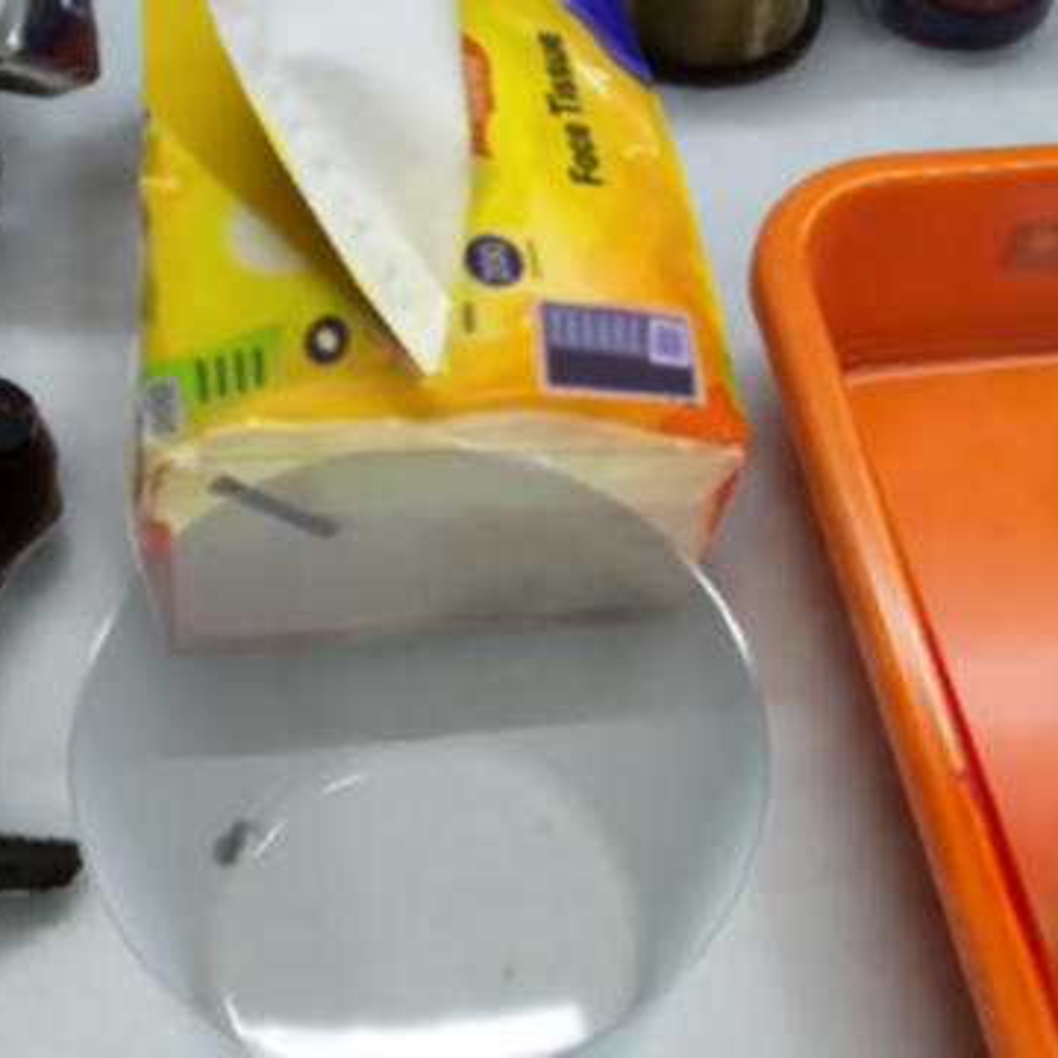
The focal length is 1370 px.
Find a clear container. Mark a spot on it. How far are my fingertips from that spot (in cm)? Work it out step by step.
Where the fingertips would meet: pixel (406, 1016), depth ≈ 9.8 cm
Clear container: pixel (342, 844), depth ≈ 24.6 cm
Forward = object depth - fingertip depth = 24.6 - 9.8 = 14.8 cm
Right of the fingertips ≈ -1.7 cm
Down from the fingertips ≈ 2.2 cm
Straight-line distance = √(forward² + right² + down²) = √(14.8² + (-1.7)² + 2.2²) = 15.1 cm
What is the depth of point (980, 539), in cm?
28.6
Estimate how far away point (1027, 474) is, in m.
0.30
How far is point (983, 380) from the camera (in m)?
0.31
